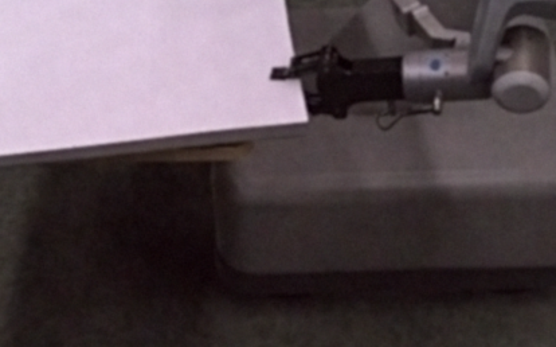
Comparing the white board at column 147, row 31 with point column 505, row 209, the object at greater depth is point column 505, row 209.
The vector from the white board at column 147, row 31 to point column 435, row 143 has a length of 57 centimetres.
Between point column 347, row 215 and point column 442, row 144, the distance is 18 centimetres.
Between point column 527, row 171 and point column 77, row 102, the distance is 73 centimetres.
